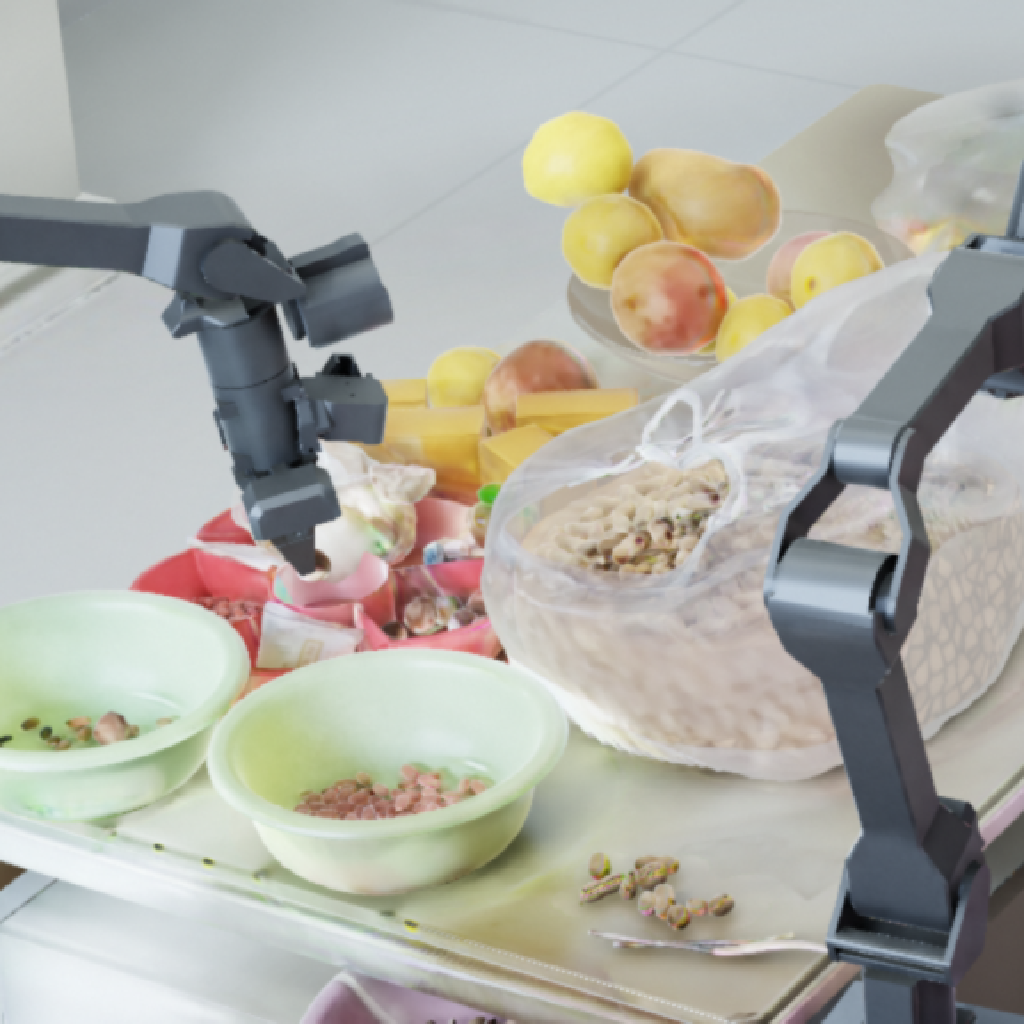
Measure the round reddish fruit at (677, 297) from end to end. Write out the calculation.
Physical size ≈ 9.1 cm
Edge pixels: (609, 297), (728, 297)
Size in pixels = 728 − 609 = 119 px
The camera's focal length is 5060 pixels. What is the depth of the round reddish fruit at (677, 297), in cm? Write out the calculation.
Depth = focal length × physical size / size in pixels = 5060 × 9.1 / 119 = 386.9 cm
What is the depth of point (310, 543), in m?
3.491
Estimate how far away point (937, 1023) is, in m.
3.103
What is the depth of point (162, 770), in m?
3.433
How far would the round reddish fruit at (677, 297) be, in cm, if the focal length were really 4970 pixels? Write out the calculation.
Depth = focal length × physical size / size in pixels = 4970 × 9.1 / 119 = 380.1 cm
